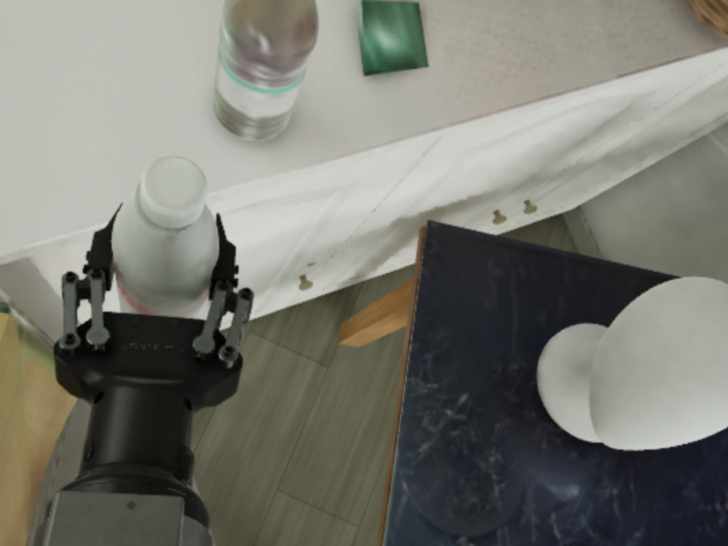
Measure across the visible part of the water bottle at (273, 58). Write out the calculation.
Real span ≈ 6.3 cm
Endpoints: (219, 39), (305, 70)
Span in pixels = sqrt((305 - 219)^2 + (70 - 39)^2) = 91 px
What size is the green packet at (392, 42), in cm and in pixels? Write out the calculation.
Real span ≈ 6.3 cm
Endpoints: (387, 1), (396, 71)
Span in pixels = sqrt((396 - 387)^2 + (71 - 1)^2) = 71 px
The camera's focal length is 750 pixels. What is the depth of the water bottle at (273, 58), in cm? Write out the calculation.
Distance = focal length * real span / span in pixels = 750 * 6.3 / 91 = 51.9 cm
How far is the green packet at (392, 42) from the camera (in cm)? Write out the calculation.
Distance = focal length * real span / span in pixels = 750 * 6.3 / 71 = 66.5 cm
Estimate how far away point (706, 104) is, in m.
1.085
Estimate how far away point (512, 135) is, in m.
0.831
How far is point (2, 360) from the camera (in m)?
0.647
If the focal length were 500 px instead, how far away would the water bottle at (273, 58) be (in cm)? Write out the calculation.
Distance = focal length * real span / span in pixels = 500 * 6.3 / 91 = 34.6 cm
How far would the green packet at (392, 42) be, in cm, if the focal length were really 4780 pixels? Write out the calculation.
Distance = focal length * real span / span in pixels = 4780 * 6.3 / 71 = 424.1 cm
